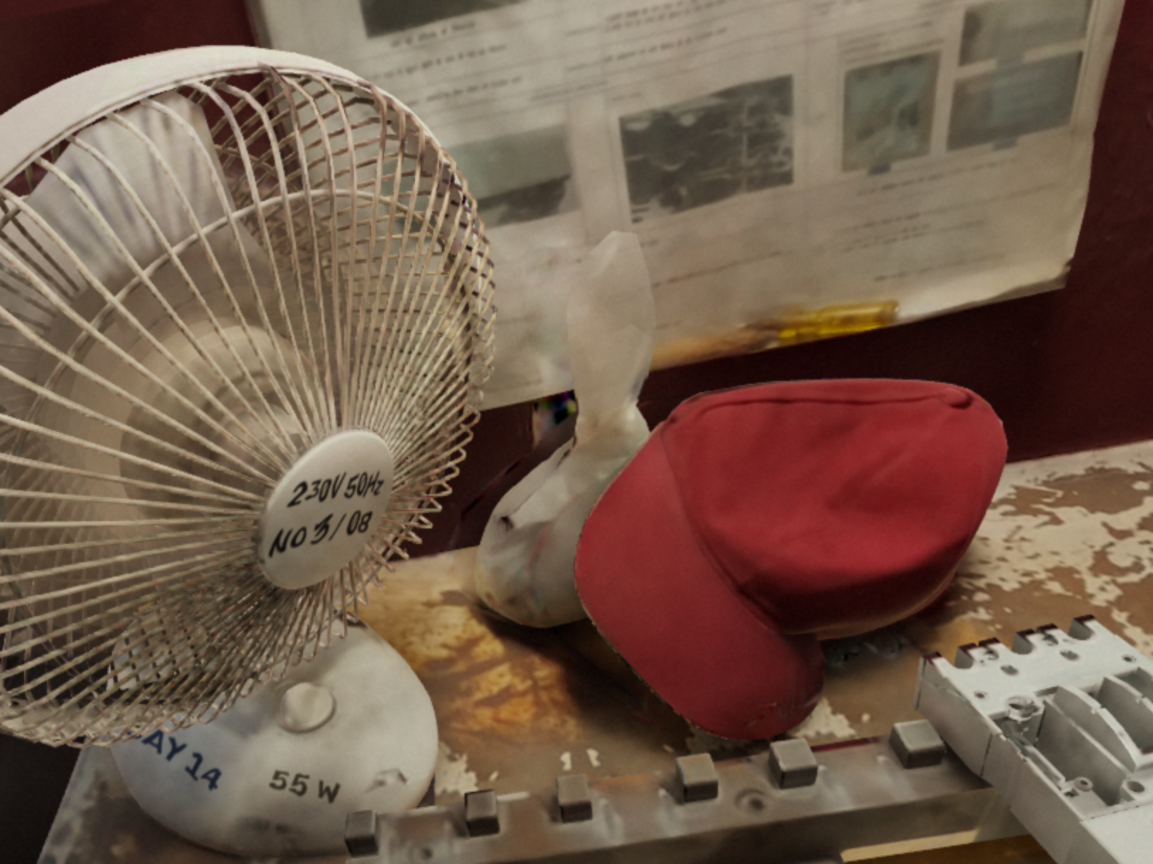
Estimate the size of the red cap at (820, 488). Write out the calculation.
True size ≈ 22.2 cm
Opposite edges: (629, 666), (935, 382)
Size in pixels = √((935 - 629)² + (666 - 382)²) = 417 px
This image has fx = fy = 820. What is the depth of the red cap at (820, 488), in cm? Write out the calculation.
Distance = focal length · true size / size in pixels = 820 · 22.2 / 417 = 43.7 cm
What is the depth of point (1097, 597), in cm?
48.3
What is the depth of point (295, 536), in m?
0.286
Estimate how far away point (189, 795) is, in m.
0.428
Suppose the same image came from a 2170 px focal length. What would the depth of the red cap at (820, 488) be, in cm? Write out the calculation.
Distance = focal length · true size / size in pixels = 2170 · 22.2 / 417 = 115.5 cm
